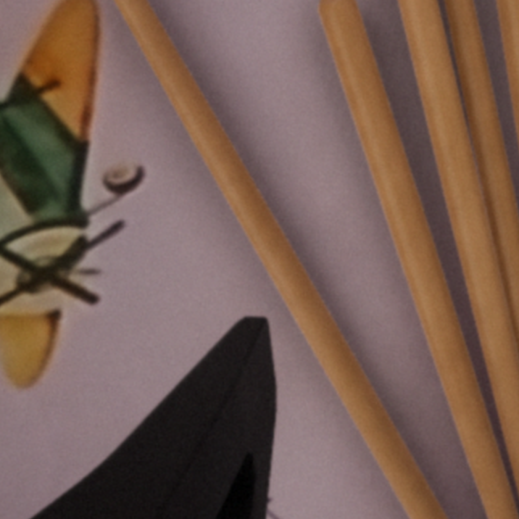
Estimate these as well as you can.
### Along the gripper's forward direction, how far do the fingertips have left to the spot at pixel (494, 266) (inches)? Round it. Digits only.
2

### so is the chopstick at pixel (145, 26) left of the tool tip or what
Yes.

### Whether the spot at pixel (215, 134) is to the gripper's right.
No.

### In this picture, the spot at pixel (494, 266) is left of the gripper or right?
right

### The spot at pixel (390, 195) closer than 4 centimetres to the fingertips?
No.

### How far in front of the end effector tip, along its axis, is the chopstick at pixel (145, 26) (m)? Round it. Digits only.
0.04

